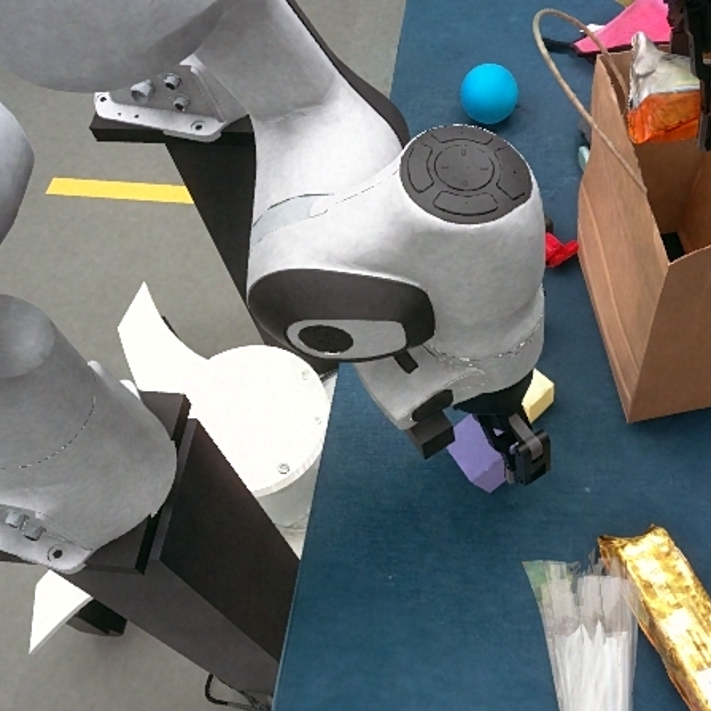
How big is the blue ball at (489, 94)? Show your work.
Real span ≈ 6.2 cm
Edges: (489, 63), (489, 123)
Span in pixels = 123 - 63 = 60 px
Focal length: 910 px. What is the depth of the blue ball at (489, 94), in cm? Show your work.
Depth = focal length * real span / span in pixels = 910 * 6.2 / 60 = 94.0 cm
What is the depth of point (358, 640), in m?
0.758
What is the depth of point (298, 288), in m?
0.507
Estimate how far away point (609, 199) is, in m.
0.762
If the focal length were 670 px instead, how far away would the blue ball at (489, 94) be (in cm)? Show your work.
Depth = focal length * real span / span in pixels = 670 * 6.2 / 60 = 69.2 cm
